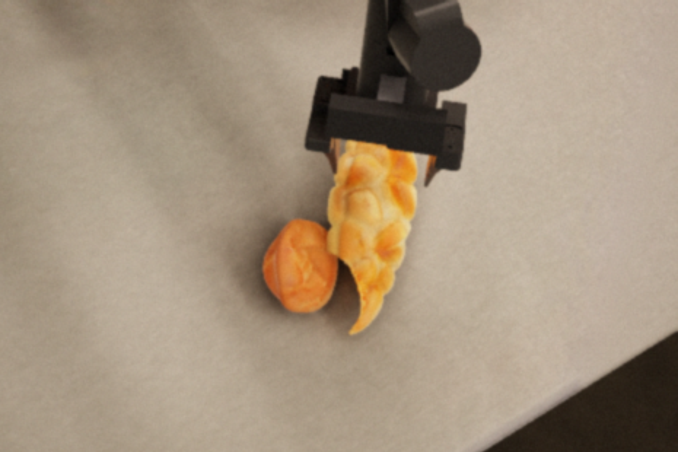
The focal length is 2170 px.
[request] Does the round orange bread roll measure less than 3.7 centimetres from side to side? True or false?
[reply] False
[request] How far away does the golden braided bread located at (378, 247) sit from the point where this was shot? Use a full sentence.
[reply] Relative to the camera, the golden braided bread located at (378, 247) sits at a depth of 185 centimetres.
